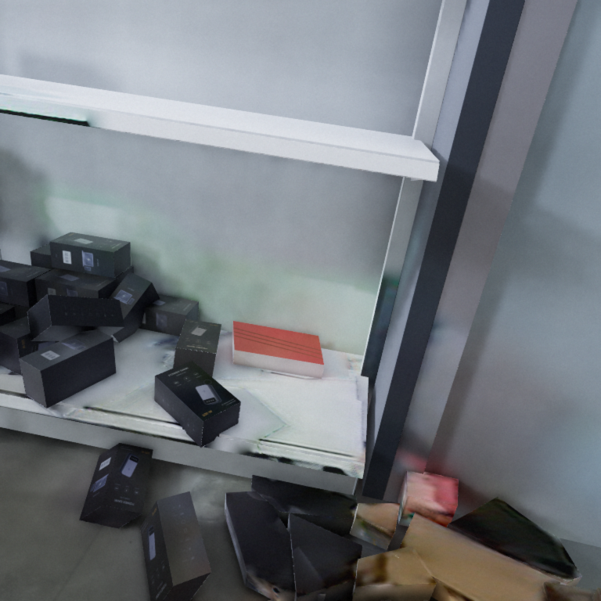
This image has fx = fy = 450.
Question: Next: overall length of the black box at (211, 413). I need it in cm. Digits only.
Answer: 19.1

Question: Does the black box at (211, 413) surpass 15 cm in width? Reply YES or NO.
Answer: NO

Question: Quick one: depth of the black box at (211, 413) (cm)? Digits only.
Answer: 93.6

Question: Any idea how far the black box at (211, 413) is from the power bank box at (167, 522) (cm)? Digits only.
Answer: 21.1

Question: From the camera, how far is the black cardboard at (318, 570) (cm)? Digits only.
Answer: 82.1

